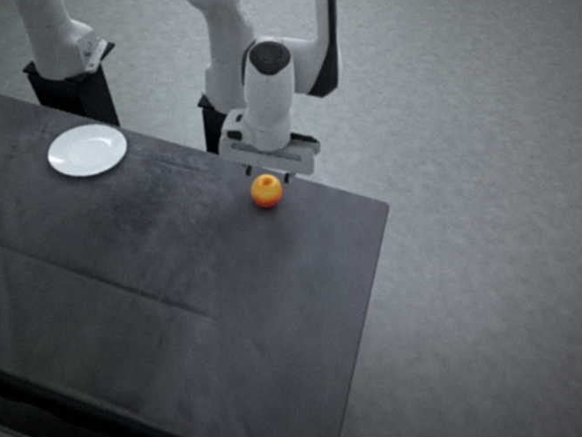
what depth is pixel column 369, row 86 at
about 2.60m
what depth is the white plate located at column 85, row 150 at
about 1.02m
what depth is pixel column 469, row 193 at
about 2.10m
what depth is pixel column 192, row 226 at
about 0.91m
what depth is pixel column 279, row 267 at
about 0.87m
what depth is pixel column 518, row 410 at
about 1.48m
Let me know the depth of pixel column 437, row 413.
about 1.45m
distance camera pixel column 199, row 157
about 1.04m
